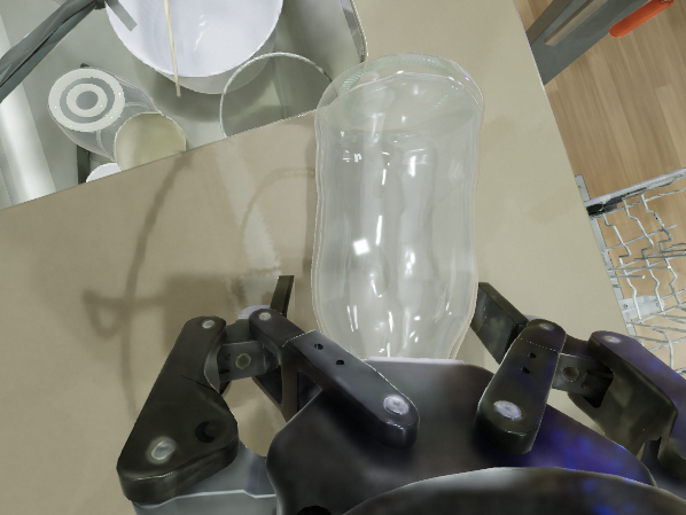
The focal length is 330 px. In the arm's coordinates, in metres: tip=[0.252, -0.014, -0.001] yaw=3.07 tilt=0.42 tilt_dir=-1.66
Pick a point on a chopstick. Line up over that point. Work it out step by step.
Chopstick: at (173, 62)
Where the gripper would land: (371, 283)
Error right in the image ~ -0.177 m
Error up in the image ~ 0.203 m
Image right, in the arm's axes = (cos(yaw), sin(yaw)) = (cos(3.07), sin(3.07)) = (-0.997, 0.072)
Image up, in the arm's axes = (-sin(yaw), cos(yaw)) = (-0.072, -0.997)
Move = error right * image right + error up * image up = -0.177 * (-0.997, 0.072) + 0.203 * (-0.072, -0.997) = (0.162, -0.215) m
Goal = tip + move = (0.252, -0.014) + (0.162, -0.215) = (0.414, -0.229) m
Length of the move = sqrt(0.162**2 + (-0.215)**2) = 0.269 m
Lined up before moving (within 0.02 m)? 0.269 >= 0.02, so no
